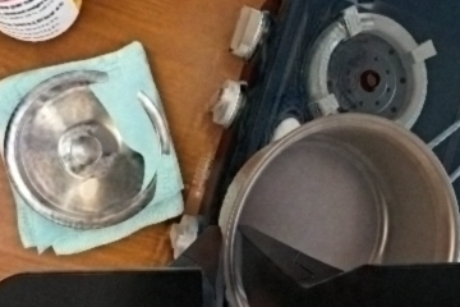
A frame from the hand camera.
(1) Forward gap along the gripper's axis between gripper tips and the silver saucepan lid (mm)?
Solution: 64
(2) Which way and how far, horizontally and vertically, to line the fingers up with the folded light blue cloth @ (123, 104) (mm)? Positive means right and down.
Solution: -59, -54
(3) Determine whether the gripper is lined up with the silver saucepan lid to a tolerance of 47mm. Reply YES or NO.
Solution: NO.
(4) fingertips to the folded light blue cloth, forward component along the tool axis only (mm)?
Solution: 74
